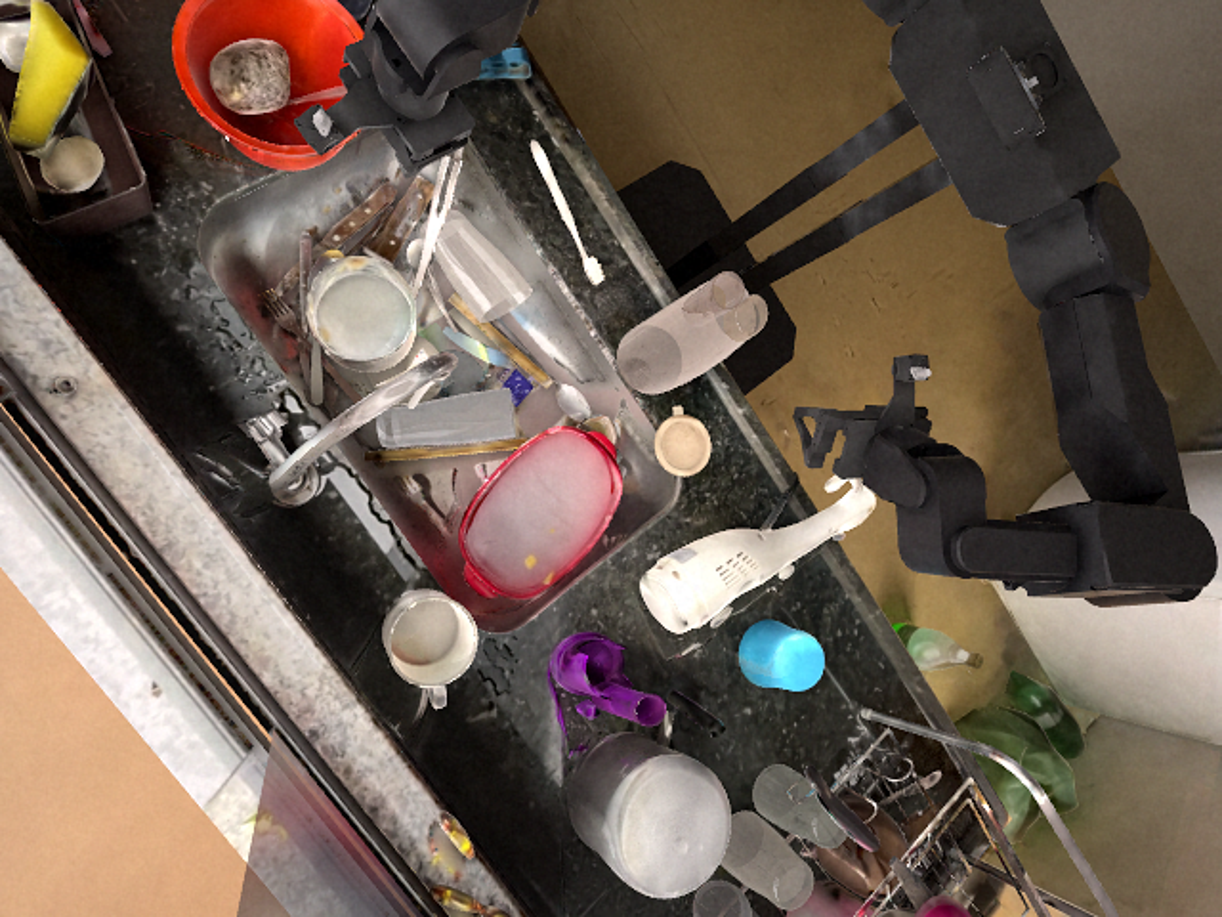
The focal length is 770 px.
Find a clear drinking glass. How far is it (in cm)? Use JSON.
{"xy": [480, 270], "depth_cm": 96.0}
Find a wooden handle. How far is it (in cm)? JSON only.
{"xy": [506, 350], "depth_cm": 101.6}
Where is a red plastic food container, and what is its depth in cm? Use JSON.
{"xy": [514, 507], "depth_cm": 92.8}
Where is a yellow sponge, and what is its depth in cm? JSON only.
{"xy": [42, 121], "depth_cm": 68.1}
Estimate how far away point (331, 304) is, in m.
0.923
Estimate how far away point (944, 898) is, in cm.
77.9
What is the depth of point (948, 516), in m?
0.700
